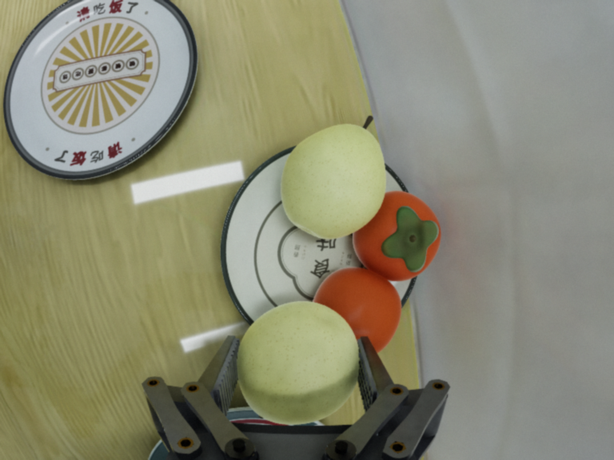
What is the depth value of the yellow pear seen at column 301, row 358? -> 150 mm
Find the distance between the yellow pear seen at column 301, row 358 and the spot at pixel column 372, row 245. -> 111 mm
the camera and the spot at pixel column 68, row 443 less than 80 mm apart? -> no
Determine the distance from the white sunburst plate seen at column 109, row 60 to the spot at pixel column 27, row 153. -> 103 mm
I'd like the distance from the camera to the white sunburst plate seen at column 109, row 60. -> 206 mm
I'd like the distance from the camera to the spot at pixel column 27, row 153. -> 178 mm
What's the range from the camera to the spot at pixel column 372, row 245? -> 232 mm
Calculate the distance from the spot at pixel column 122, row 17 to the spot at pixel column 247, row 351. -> 288 mm
